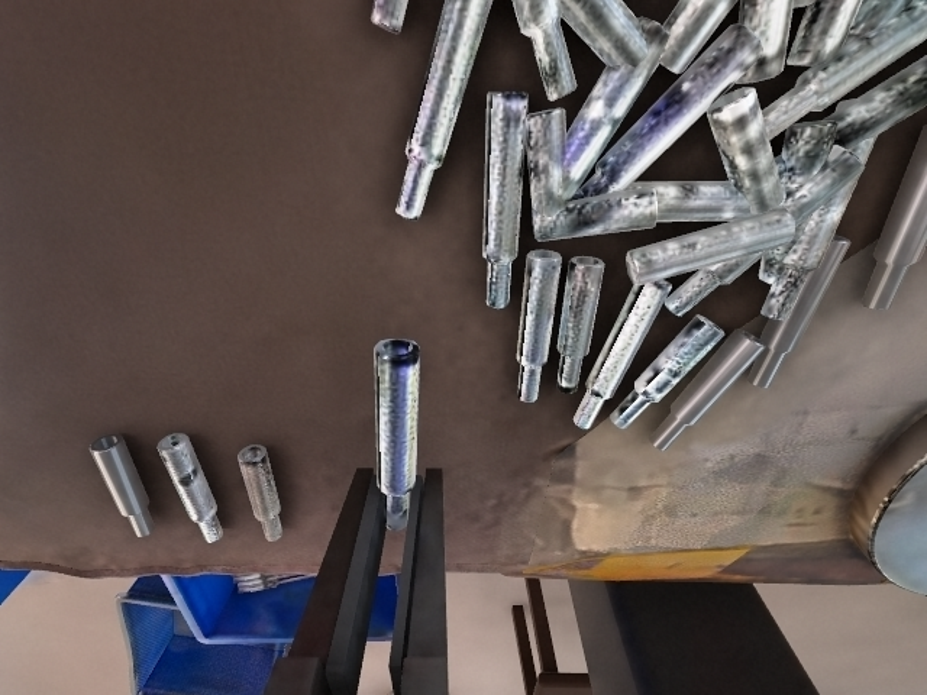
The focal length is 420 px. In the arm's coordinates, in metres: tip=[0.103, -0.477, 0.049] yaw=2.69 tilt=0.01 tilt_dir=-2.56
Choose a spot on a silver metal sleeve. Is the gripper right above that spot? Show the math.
Silver metal sleeve: at (136, 511)
Where the gripper would land: (414, 405)
Gap right in the picture ≈ -0.101 m
Gap up in the picture ≈ -0.041 m
Picture right, in the arm's axes = (cos(yaw), sin(yaw)) = (cos(2.69), sin(2.69)) = (-0.900, 0.436)
Picture up, in the arm's axes = (-sin(yaw), cos(yaw)) = (-0.436, -0.900)
Move = gap right * picture right + gap up * picture up = -0.101 * (-0.900, 0.436) + (-0.041) * (-0.436, -0.900) = (0.109, -0.007) m
Goal = tip + move = (0.103, -0.477) + (0.109, -0.007) = (0.212, -0.484) m
Distance to move = sqrt(0.109^2 + (-0.007)^2) = 0.109 m
Lined up (within 0.02 m)? 0.109 >= 0.02, so no
